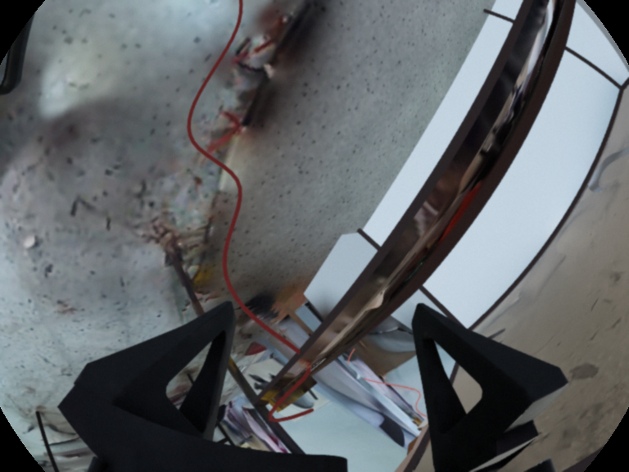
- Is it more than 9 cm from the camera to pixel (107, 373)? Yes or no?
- no
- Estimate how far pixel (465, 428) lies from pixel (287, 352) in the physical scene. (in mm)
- 1641 mm
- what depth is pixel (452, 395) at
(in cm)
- 7.8 cm
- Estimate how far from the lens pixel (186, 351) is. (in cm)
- 6.8 cm
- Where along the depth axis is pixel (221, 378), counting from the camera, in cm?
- 9.2 cm
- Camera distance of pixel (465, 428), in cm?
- 5.3 cm
